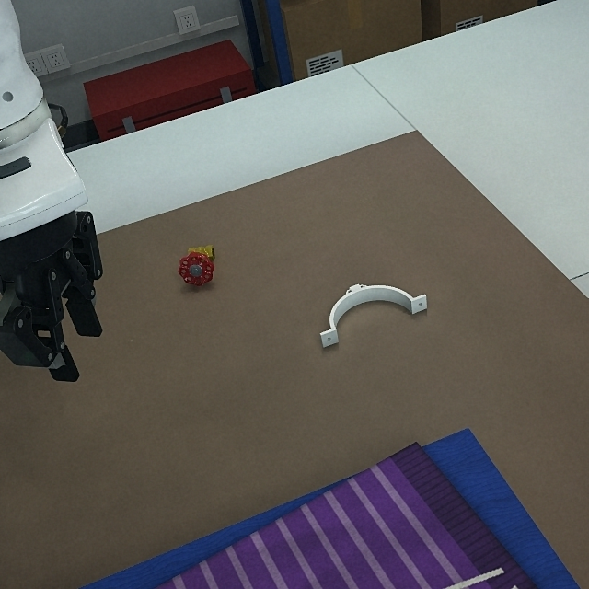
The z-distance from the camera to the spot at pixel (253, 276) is 1.086 m.
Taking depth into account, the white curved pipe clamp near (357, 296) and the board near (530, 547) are 0.452 m apart.
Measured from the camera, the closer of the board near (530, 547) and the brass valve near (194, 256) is the board.
